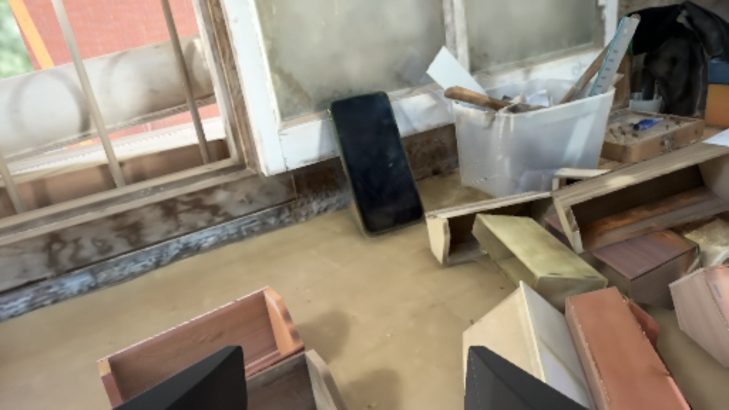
The estimated depth of the weathered wooden box located at (620,194) from the camera is 417 mm.
The estimated depth of pixel (266,406) from the camera is 295 mm.
The estimated depth of pixel (222,298) from the camera is 483 mm.
The estimated depth of pixel (64,362) from the camera is 421 mm.
The estimated depth of pixel (463,181) from the camera is 646 mm.
